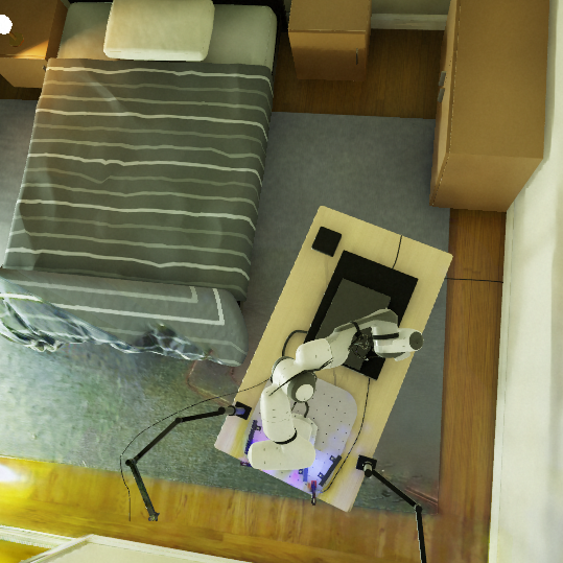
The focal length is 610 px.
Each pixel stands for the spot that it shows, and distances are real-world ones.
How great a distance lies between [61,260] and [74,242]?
130mm

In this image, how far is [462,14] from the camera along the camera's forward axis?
309.2 cm

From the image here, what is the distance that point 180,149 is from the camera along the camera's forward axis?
3.58 meters

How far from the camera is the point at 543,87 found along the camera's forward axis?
2.95m

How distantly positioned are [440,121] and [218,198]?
133.1 cm

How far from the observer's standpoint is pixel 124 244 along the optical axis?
3.52 meters

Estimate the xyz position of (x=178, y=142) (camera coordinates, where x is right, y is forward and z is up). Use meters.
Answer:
(-0.616, 3.596, 0.827)

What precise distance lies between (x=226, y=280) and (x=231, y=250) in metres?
0.18

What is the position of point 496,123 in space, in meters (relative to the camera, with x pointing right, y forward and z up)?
(1.040, 2.943, 0.763)

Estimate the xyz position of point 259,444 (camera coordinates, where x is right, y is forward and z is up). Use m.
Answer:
(-0.084, 2.301, -0.619)

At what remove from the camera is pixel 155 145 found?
3.62 metres

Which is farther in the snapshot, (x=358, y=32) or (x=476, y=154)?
(x=358, y=32)

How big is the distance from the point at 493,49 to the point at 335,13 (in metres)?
0.96

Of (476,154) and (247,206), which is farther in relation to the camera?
(247,206)

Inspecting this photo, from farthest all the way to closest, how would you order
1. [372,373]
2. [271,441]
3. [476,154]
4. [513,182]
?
1. [513,182]
2. [476,154]
3. [372,373]
4. [271,441]

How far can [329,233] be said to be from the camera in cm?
280.7

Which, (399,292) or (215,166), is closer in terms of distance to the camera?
(399,292)

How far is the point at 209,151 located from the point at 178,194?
1.032 feet

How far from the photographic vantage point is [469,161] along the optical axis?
3.00 metres

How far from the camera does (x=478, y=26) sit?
10.056ft

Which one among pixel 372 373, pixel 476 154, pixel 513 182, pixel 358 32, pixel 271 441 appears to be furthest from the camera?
pixel 358 32

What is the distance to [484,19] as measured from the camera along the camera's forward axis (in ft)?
10.07

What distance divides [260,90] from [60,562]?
279.1cm
